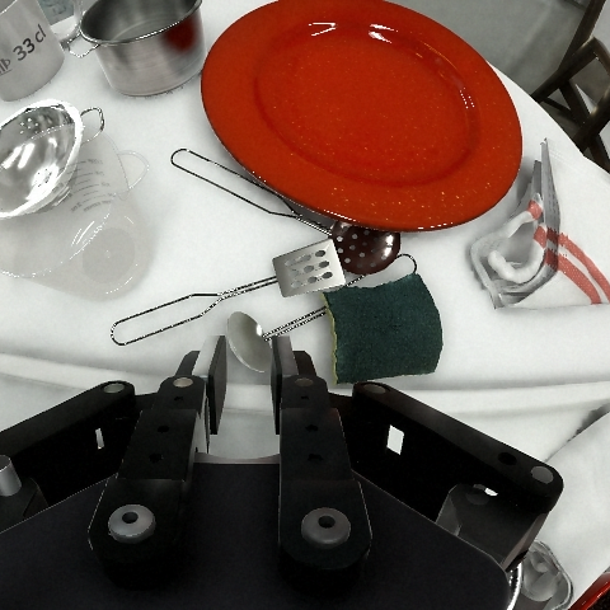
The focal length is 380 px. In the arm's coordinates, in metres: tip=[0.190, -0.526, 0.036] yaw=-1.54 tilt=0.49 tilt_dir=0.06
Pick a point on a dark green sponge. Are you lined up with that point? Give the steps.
Dark green sponge: pixel (388, 343)
Spot straight below the gripper: (254, 366)
Error right in the picture ≈ 0.074 m
Error up in the picture ≈ 0.012 m
Picture right, in the arm's axes = (cos(yaw), sin(yaw)) = (cos(-1.54), sin(-1.54)) = (0.031, -1.000)
Picture up, in the arm's axes = (-sin(yaw), cos(yaw)) = (1.000, 0.031)
Move = error right · picture right + error up · picture up = 0.074 · (0.031, -1.000) + 0.012 · (1.000, 0.031) = (0.014, -0.074) m
New position = tip + move = (0.190, -0.526) + (0.014, -0.074) = (0.204, -0.600) m
Distance to move = √(0.014² + (-0.074)²) = 0.075 m
Lined up (within 0.02 m)? 0.075 ≥ 0.02, so no
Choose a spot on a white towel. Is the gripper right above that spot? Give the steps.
White towel: pixel (553, 233)
Spot straight below the gripper: (254, 366)
Error right in the picture ≈ 0.199 m
Error up in the picture ≈ 0.078 m
Picture right, in the arm's axes = (cos(yaw), sin(yaw)) = (cos(-1.54), sin(-1.54)) = (0.031, -1.000)
Picture up, in the arm's axes = (-sin(yaw), cos(yaw)) = (1.000, 0.031)
Move = error right · picture right + error up · picture up = 0.199 · (0.031, -1.000) + 0.078 · (1.000, 0.031) = (0.084, -0.197) m
New position = tip + move = (0.190, -0.526) + (0.084, -0.197) = (0.274, -0.723) m
Distance to move = √(0.084² + (-0.197)²) = 0.214 m
Lined up (within 0.02 m)? 0.214 ≥ 0.02, so no
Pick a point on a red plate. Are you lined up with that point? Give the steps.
Red plate: pixel (282, 70)
Spot straight below the gripper: (254, 366)
Error right in the picture ≈ 0.022 m
Error up in the picture ≈ 0.233 m
Picture right, in the arm's axes = (cos(yaw), sin(yaw)) = (cos(-1.54), sin(-1.54)) = (0.031, -1.000)
Picture up, in the arm's axes = (-sin(yaw), cos(yaw)) = (1.000, 0.031)
Move = error right · picture right + error up · picture up = 0.022 · (0.031, -1.000) + 0.233 · (1.000, 0.031) = (0.234, -0.015) m
New position = tip + move = (0.190, -0.526) + (0.234, -0.015) = (0.424, -0.541) m
Distance to move = √(0.234² + (-0.015)²) = 0.234 m
Lined up (within 0.02 m)? 0.234 ≥ 0.02, so no
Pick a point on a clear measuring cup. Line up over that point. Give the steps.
Clear measuring cup: pixel (93, 219)
Spot straight below the gripper: (254, 366)
Error right in the picture ≈ -0.111 m
Error up in the picture ≈ 0.097 m
Picture right, in the arm's axes = (cos(yaw), sin(yaw)) = (cos(-1.54), sin(-1.54)) = (0.031, -1.000)
Picture up, in the arm's axes = (-sin(yaw), cos(yaw)) = (1.000, 0.031)
Move = error right · picture right + error up · picture up = -0.111 · (0.031, -1.000) + 0.097 · (1.000, 0.031) = (0.094, 0.114) m
New position = tip + move = (0.190, -0.526) + (0.094, 0.114) = (0.284, -0.412) m
Distance to move = √(0.094² + 0.114²) = 0.148 m
Lined up already (within 0.02 m)? 0.148 ≥ 0.02, so no
